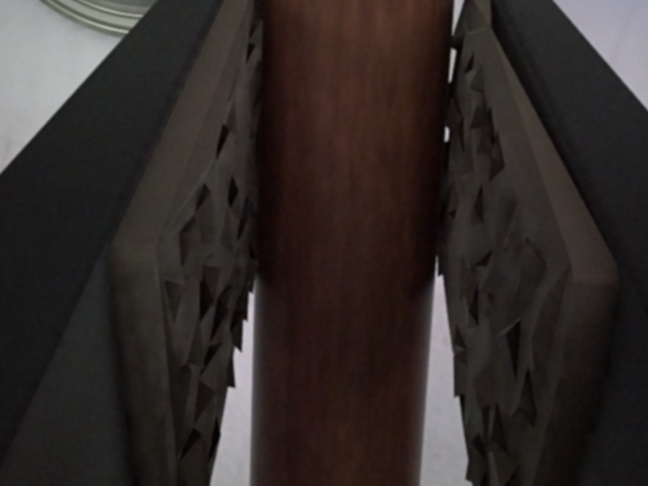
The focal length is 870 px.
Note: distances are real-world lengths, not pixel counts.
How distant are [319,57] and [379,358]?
0.03 m

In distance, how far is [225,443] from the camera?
9.04 inches

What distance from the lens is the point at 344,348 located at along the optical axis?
0.244 feet

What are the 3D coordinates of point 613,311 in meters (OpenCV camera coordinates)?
(0.013, 0.003, 0.038)

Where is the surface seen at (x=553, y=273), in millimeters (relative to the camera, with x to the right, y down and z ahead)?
(10, 1, 40)

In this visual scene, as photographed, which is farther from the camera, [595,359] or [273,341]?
[273,341]

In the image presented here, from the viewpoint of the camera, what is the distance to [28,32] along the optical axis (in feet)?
0.83

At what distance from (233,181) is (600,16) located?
0.15 m

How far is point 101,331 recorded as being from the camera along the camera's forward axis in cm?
3.7

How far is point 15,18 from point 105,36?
1.27 inches

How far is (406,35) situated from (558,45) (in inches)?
0.54

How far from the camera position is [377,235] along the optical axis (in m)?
0.07

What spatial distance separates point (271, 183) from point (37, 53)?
0.652 feet

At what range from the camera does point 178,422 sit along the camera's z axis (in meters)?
0.04

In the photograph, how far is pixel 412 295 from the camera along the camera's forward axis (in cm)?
7.6

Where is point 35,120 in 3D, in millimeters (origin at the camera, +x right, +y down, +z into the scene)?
(-83, -35, 252)

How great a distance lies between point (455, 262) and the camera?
7.0 cm

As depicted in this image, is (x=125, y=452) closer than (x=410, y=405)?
Yes

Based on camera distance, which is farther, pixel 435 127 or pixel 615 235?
pixel 435 127

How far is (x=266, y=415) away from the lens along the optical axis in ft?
0.26

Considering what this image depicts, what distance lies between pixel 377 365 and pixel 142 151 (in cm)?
3.7
